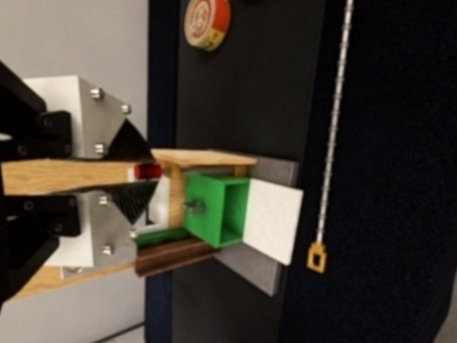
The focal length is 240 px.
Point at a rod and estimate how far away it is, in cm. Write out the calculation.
Pixel: (148, 175)
Edge pixels: (133, 172), (170, 172)
Size in the image = 170 - 133 = 37 px
Actual size ≈ 4.0 cm
Distance from the camera = focal length * actual size / size in the image = 240 * 4.0 / 37 = 25.9 cm
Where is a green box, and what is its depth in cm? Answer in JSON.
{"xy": [217, 222], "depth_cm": 31.3}
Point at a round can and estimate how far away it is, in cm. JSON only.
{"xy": [210, 14], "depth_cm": 35.1}
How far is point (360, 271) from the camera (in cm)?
25.1
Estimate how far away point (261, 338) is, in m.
0.368
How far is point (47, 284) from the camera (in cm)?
29.2
